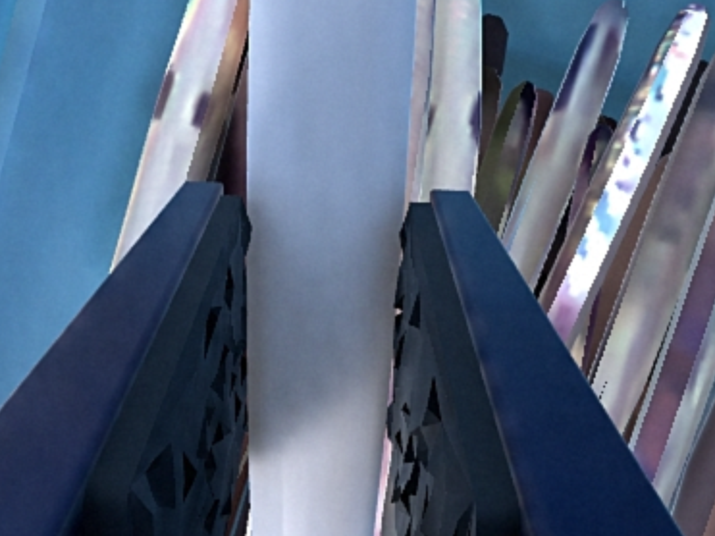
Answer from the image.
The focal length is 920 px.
the surface at (677, 234) distance from lens = 169 millimeters
3D distance between the surface at (677, 234) and the surface at (688, 159) = 14 millimeters
the surface at (648, 249) observed depth = 170 millimeters
Euclidean distance the surface at (147, 147) to the surface at (264, 107) = 92 millimeters
the surface at (264, 107) distance from viewpoint = 85 millimeters
